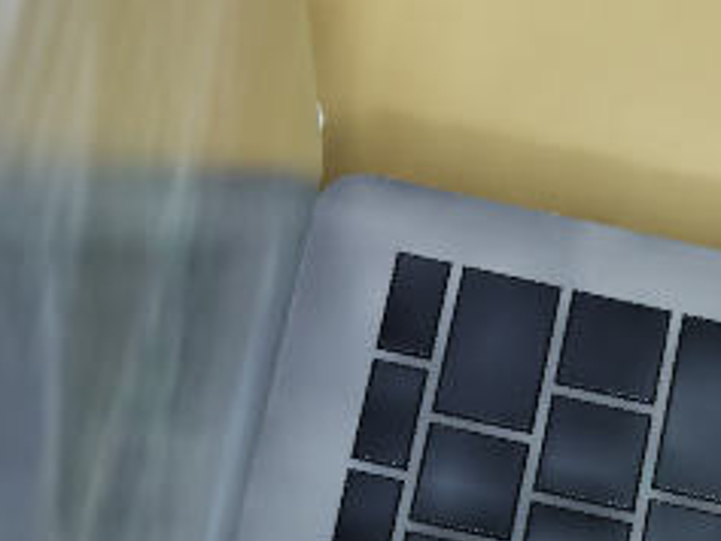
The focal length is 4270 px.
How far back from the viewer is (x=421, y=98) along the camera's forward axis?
2.470 feet

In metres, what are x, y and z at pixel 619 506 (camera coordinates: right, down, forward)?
(0.042, 0.038, 0.697)

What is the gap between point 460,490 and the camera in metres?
0.695

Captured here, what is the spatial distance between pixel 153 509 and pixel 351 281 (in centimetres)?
10.7

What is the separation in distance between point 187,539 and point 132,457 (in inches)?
2.03

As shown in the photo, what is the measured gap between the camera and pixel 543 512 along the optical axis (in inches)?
27.35

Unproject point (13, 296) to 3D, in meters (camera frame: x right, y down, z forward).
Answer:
(-0.042, 0.003, 0.513)

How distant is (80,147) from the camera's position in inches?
21.18

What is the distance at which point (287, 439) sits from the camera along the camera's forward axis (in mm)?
698

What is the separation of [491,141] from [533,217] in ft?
0.096

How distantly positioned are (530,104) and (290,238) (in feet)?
0.237

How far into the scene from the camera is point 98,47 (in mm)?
541

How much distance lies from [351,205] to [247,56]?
8.4 cm

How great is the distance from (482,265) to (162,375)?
0.394ft

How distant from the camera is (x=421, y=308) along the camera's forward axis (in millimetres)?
712

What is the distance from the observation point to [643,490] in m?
0.699

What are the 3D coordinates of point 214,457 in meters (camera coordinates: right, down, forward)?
(-0.023, 0.029, 0.659)

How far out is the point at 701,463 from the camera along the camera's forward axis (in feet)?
2.304
